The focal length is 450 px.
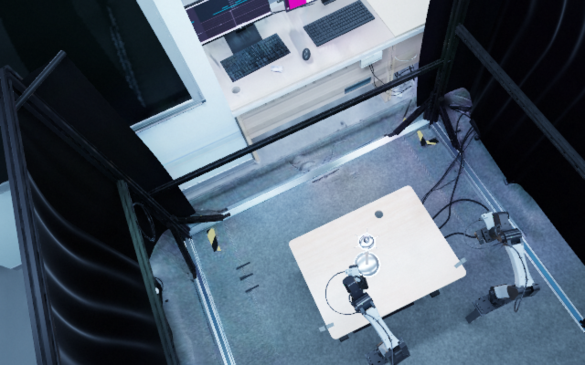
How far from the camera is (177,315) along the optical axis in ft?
10.24

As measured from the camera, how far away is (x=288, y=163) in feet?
11.51

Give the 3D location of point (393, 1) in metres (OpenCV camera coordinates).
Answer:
(0.697, -1.252, 3.100)

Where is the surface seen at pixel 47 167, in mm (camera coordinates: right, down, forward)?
(-1088, -67, 2000)

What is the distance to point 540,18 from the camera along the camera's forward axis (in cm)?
241.2

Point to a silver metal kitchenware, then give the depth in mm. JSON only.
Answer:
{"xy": [372, 261], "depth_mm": 2466}

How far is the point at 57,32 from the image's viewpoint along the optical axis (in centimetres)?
197.9

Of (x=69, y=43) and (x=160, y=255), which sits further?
(x=160, y=255)

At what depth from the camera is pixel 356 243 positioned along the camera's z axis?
2542mm

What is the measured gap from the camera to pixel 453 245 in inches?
120.53

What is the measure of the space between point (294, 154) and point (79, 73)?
1924 millimetres

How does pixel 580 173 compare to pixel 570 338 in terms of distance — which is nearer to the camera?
pixel 580 173

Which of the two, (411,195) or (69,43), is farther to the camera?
(411,195)

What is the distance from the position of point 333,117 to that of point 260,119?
2.526 feet

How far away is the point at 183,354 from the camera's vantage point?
3.00m

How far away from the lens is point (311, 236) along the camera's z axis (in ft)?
8.52

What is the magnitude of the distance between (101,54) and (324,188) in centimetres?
180.5

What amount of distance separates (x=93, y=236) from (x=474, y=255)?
7.881 ft
